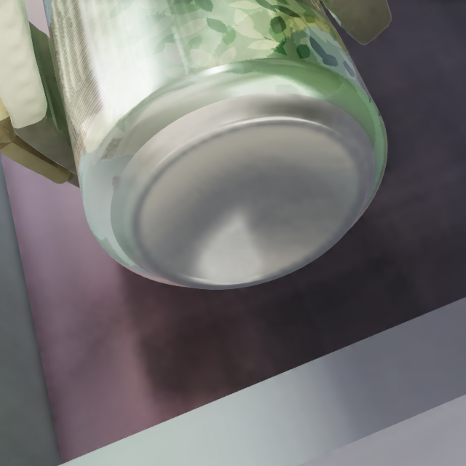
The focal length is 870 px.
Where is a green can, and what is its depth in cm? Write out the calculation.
Location: (261, 112)
Edge pixels: (71, 144), (387, 144)
Span in pixels = 387 - 71 = 316 px
Real span ≈ 6.4 cm
Depth = focal length × real span / span in pixels = 870 × 6.4 / 316 = 17.6 cm
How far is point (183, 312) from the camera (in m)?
0.270
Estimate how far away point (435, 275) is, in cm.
26.5
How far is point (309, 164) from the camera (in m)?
0.184
